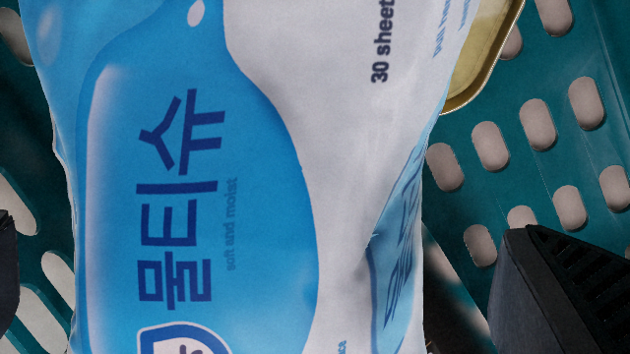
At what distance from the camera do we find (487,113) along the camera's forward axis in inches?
8.93

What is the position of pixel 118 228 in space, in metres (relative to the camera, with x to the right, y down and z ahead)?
(-0.034, 0.009, 0.109)

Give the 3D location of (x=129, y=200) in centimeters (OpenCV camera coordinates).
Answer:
(-3.1, 0.4, 10.7)

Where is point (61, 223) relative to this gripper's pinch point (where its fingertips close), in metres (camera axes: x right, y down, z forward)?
(-0.076, -0.001, 0.090)

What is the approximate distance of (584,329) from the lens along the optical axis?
0.094m

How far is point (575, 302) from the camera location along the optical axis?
0.100 meters

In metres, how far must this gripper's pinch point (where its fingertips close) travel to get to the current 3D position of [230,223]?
0.027

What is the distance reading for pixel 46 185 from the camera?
220 mm

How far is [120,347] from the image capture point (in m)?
0.117

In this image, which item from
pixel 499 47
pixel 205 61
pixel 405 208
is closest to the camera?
pixel 205 61

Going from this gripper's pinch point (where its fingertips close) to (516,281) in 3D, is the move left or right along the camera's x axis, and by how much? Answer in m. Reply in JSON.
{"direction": "right", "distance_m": 0.047}

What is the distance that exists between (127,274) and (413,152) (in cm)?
5.6

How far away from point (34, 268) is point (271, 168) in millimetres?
132

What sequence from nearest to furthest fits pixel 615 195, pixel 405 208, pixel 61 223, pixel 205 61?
pixel 205 61 → pixel 405 208 → pixel 61 223 → pixel 615 195

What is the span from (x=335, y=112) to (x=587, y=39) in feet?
0.494

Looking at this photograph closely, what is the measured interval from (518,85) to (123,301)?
6.33 inches

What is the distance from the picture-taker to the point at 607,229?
246 mm

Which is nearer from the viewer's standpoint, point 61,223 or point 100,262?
point 100,262

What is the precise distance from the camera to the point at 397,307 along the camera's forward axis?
12.9 cm

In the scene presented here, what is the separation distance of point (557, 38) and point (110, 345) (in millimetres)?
173

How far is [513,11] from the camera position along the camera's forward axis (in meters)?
0.145

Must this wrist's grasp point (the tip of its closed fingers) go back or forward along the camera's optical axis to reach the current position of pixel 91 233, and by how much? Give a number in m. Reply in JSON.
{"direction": "back", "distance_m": 0.017}

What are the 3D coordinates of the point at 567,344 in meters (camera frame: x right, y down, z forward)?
(0.036, 0.024, 0.091)

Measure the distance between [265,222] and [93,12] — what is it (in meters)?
0.045

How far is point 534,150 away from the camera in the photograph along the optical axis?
23.3 centimetres

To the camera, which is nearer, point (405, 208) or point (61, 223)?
point (405, 208)

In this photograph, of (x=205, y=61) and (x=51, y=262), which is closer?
(x=205, y=61)
